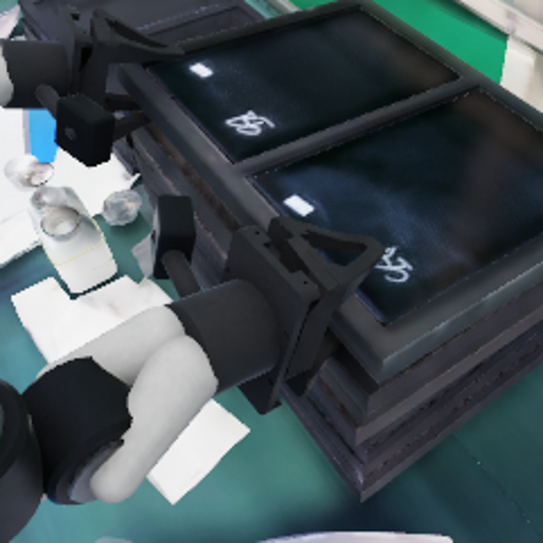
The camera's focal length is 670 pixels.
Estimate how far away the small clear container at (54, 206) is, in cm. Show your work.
True size ≈ 16.4 cm
Opposite edges: (26, 155), (96, 284)
Apparent size = √((96 − 26)² + (284 − 155)²) = 147 px
Distance = focal length × true size / apparent size = 670 × 16.4 / 147 = 74.7 cm
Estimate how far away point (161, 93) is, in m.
0.591
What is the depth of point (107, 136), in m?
0.500
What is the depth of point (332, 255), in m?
0.470
